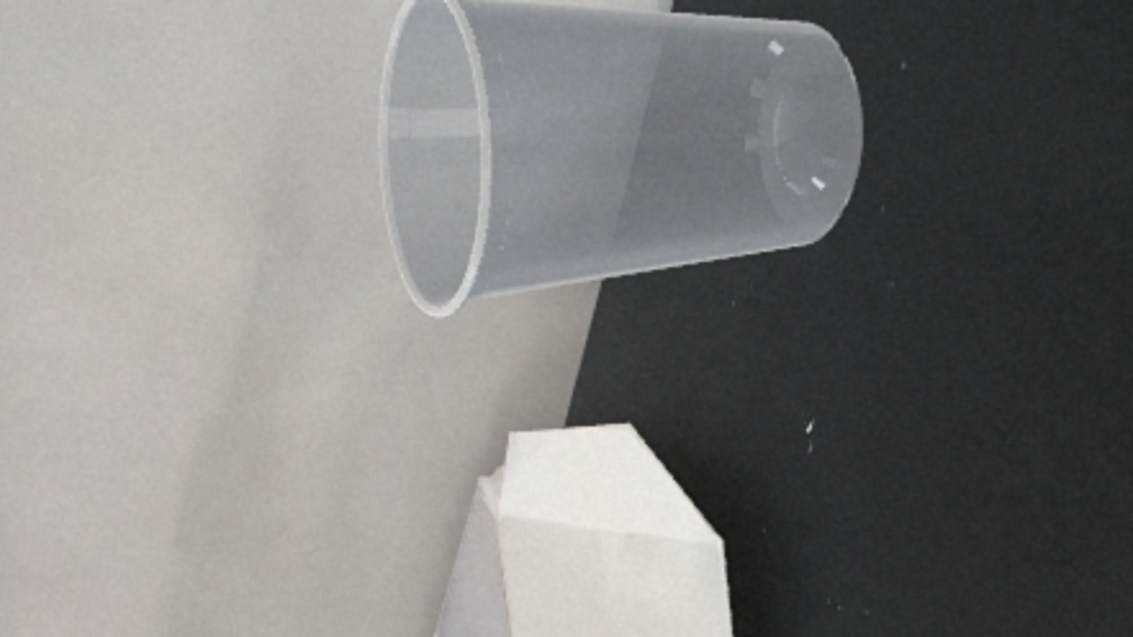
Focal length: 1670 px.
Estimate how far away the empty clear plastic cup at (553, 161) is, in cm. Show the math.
True size ≈ 12.9 cm
Edge pixels: (378, 142), (849, 193)
Size in pixels = sqrt((849 - 378)^2 + (193 - 142)^2) = 474 px
Distance from the camera = focal length * true size / size in pixels = 1670 * 12.9 / 474 = 45.4 cm
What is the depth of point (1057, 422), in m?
0.380
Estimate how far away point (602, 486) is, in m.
0.560
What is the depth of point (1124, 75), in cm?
35.1
